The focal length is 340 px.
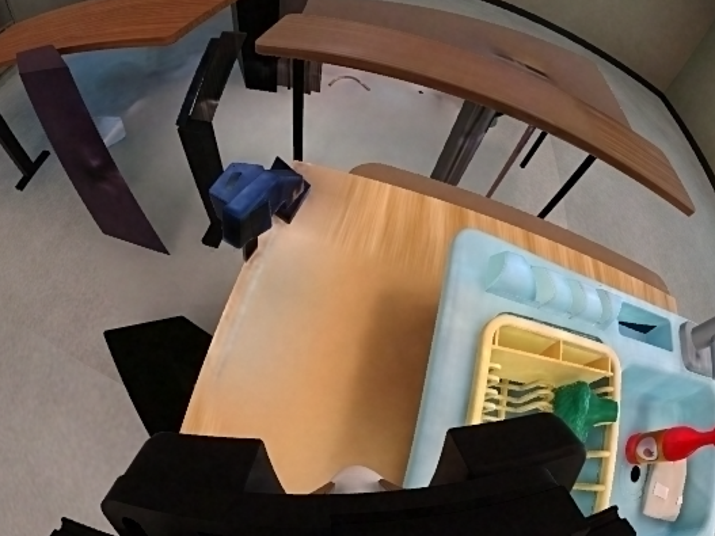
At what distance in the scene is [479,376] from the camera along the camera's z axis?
0.185m

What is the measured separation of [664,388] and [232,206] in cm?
44.6

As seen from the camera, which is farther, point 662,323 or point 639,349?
point 662,323

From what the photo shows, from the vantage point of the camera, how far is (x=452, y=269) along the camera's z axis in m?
0.229

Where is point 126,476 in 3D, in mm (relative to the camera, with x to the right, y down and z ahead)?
(-30, 27, 31)

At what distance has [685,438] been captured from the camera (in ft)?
0.537

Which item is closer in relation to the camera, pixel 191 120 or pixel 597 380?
pixel 597 380

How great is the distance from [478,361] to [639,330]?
24.0 cm

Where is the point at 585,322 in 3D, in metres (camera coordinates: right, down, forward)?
(0.177, 0.040, 0.220)

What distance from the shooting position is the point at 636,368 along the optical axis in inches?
8.62

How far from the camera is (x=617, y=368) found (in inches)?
7.82

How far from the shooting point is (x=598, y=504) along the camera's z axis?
6.01 inches

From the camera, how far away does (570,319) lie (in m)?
0.222

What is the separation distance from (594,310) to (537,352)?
0.180 ft

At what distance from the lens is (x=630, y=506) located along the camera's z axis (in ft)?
0.653

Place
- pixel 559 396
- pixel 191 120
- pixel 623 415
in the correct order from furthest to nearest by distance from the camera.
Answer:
1. pixel 191 120
2. pixel 623 415
3. pixel 559 396

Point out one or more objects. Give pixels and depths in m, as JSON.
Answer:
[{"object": "yellow dish rack", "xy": [520, 339], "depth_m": 0.218}, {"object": "red bottle", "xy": [645, 449], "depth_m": 0.202}, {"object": "blue clamp", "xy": [272, 192], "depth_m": 0.260}]
